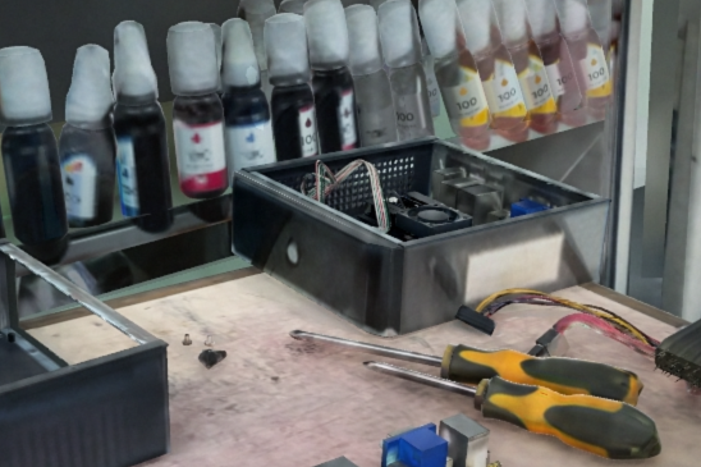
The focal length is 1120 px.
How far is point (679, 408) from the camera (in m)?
0.639
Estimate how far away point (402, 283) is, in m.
0.698
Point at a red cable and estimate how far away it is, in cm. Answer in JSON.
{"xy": [555, 346], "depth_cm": 68.1}
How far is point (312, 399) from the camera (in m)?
0.636
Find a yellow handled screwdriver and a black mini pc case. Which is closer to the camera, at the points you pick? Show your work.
Yellow handled screwdriver: pixel (519, 407), depth ≈ 60.3 cm
Black mini pc case: pixel (546, 248), depth ≈ 76.7 cm
Compare the depths: 60.3 < 76.7
Closer to the camera: yellow handled screwdriver
